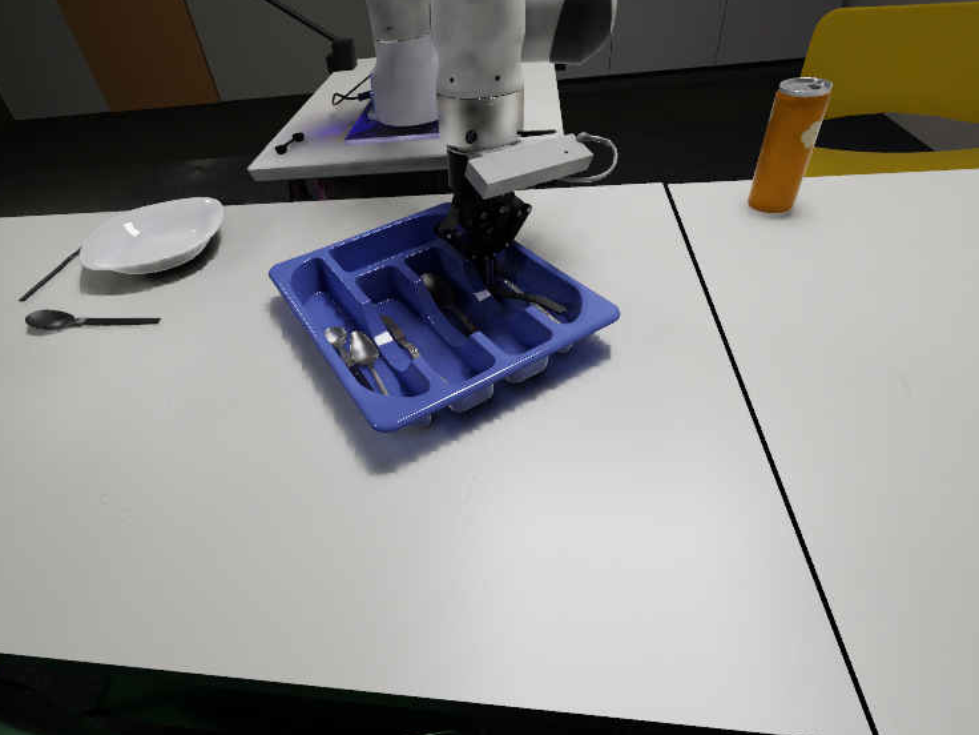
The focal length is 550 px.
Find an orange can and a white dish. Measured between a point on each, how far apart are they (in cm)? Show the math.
Orange can: at (789, 127), depth ~ 67.6 cm
White dish: at (152, 228), depth ~ 91.7 cm
Offset in the image plane ~ 90.6 cm
Depth offset = 91.7 - 67.6 = 24.1 cm
Total distance = sqrt(offset in the image plane**2 + depth offset**2) = sqrt(90.6**2 + 24.1**2) = 93.8 cm
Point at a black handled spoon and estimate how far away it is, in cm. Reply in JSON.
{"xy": [55, 317], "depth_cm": 75.9}
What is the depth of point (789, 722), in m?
0.328
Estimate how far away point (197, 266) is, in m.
0.829
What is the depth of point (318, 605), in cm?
41.5
